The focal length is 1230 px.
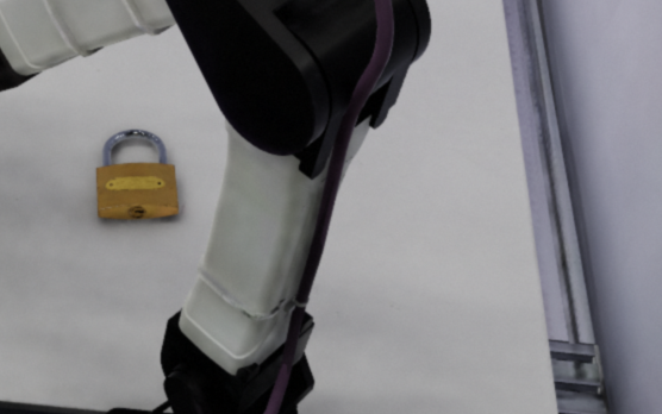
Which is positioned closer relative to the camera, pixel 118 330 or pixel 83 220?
pixel 118 330

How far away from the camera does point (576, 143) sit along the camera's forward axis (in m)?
1.183

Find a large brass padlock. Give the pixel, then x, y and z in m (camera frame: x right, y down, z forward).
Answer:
(117, 198), at (-0.177, -0.007, 1.009)

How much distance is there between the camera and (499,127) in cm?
116.0

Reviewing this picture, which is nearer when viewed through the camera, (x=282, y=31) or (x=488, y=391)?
(x=282, y=31)

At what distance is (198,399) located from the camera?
0.732 meters

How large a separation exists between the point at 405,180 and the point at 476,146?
8.6 cm

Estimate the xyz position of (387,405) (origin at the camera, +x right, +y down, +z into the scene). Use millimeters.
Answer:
(42, 147, 920)

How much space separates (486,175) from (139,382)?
383mm

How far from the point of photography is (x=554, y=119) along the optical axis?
1.207m

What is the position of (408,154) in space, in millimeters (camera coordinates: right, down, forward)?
(70, -48, 1118)

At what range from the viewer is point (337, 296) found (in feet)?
3.241

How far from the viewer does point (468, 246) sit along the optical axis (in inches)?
41.17

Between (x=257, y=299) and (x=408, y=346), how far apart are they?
30.7 centimetres

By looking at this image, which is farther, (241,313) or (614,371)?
(614,371)

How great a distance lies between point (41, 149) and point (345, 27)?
1.900ft

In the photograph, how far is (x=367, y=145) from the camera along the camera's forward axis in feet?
3.672

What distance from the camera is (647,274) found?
3.058ft
